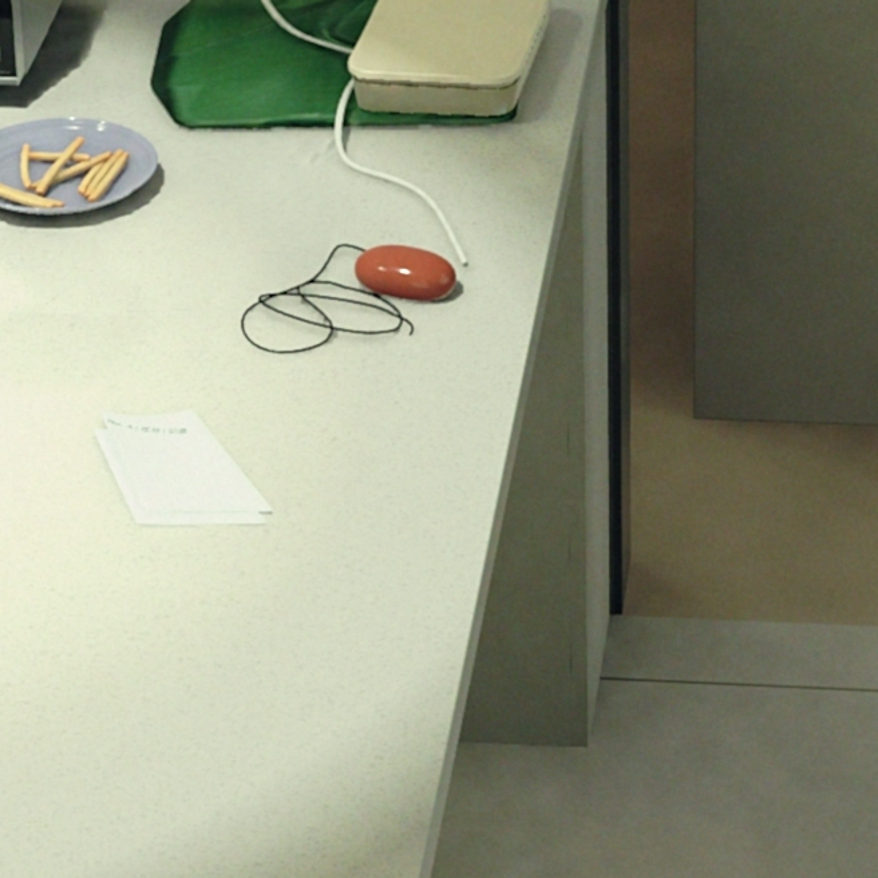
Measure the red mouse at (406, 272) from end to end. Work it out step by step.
Real span ≈ 9.8 cm
Edges: (354, 262), (456, 282)
Span in the image = √((456 - 354)² + (282 - 262)²) = 104 px
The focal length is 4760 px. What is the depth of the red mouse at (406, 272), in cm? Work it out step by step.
Depth = focal length · real span / span in the image = 4760 · 9.8 / 104 = 448.5 cm
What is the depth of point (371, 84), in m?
4.706
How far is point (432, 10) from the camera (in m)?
4.811
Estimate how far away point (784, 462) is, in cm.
572.4
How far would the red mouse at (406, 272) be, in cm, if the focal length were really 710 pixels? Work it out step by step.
Depth = focal length · real span / span in the image = 710 · 9.8 / 104 = 66.9 cm
